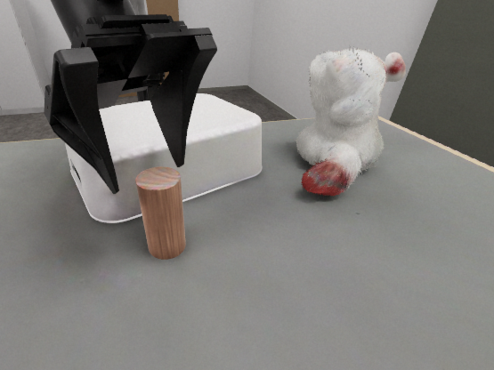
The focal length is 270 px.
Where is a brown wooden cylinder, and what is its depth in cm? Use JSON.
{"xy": [168, 224], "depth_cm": 27.3}
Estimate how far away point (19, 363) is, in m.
0.215
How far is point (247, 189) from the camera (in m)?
0.418
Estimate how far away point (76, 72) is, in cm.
15.6
